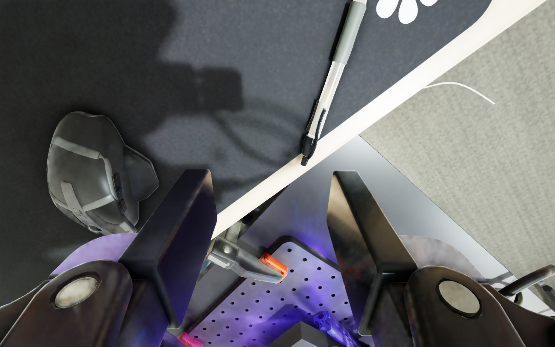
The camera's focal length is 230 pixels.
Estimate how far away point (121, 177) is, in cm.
20.4
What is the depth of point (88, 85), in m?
0.190
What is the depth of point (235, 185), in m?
0.230
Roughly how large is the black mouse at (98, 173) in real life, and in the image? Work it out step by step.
Actual size ≈ 8.8 cm
Edges: (75, 221), (119, 133)
Size in the image = √((119 - 75)² + (221 - 133)²) = 98 px
